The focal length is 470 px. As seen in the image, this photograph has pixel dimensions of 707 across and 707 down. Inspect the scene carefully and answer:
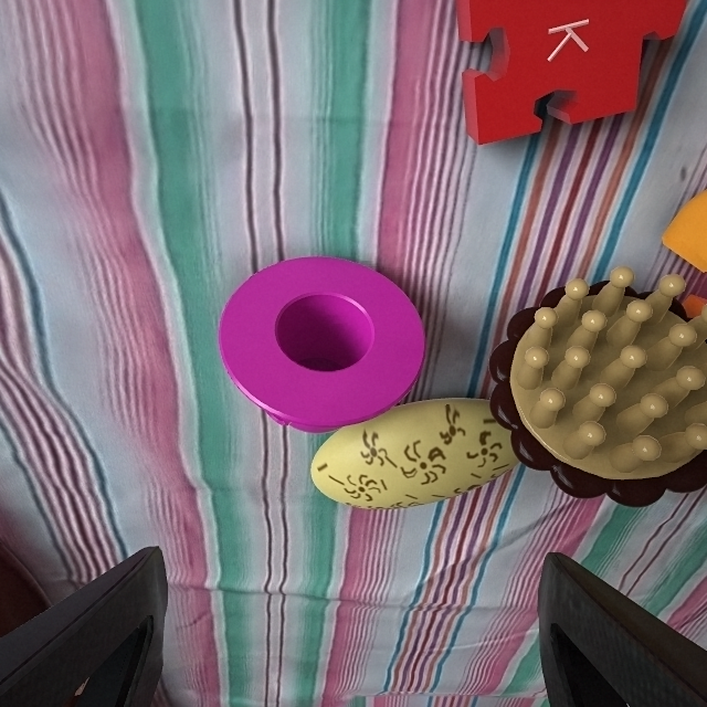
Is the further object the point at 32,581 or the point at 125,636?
the point at 32,581

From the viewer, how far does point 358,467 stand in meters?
0.164

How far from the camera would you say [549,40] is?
101 millimetres

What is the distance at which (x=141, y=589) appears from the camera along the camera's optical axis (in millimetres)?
82

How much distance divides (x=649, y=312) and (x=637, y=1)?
67mm

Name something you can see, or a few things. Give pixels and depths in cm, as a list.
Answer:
- brown scalp massage brush (586, 354): 11.6 cm
- magenta toy (285, 322): 13.7 cm

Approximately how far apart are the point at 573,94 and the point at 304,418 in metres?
0.098

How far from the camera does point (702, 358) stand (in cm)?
12.9

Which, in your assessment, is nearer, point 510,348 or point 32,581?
point 510,348

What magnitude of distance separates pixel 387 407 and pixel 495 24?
3.46 inches

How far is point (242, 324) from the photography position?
127mm

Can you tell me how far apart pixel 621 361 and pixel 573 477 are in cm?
3.4

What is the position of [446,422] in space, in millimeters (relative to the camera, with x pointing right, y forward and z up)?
(31, 157, -23)

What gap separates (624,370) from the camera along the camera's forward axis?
12.0cm

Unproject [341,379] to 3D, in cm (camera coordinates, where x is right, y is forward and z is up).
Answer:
(-0.3, 12.1, -0.7)

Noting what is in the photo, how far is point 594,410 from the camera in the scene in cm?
11.9

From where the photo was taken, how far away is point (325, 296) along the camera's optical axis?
13.8 centimetres

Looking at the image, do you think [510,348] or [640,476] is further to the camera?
[510,348]
